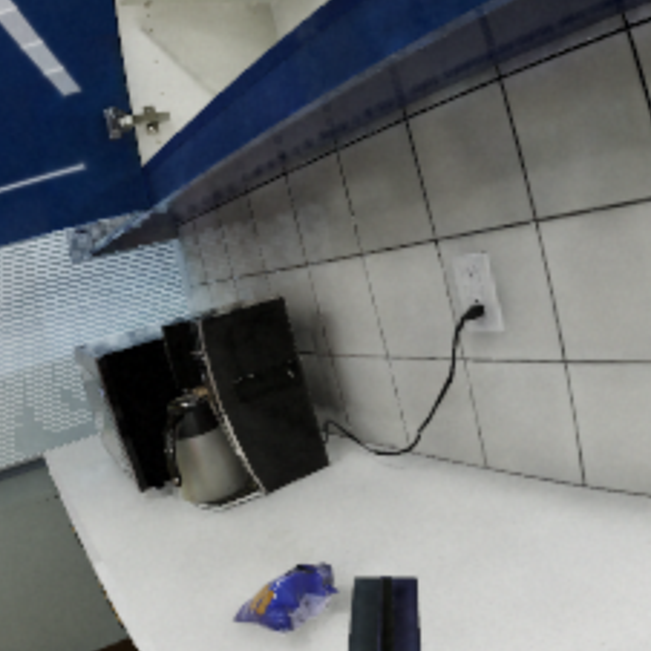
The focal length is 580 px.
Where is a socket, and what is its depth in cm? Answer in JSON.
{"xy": [482, 283], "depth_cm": 86.0}
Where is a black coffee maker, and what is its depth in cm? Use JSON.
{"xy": [200, 347], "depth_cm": 100.8}
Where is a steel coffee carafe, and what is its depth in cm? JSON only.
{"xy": [197, 445], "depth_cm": 103.5}
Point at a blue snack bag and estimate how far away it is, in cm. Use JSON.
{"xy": [289, 606], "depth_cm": 58.8}
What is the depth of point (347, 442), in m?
1.254
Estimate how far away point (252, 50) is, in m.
1.086
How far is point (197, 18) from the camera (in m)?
1.017
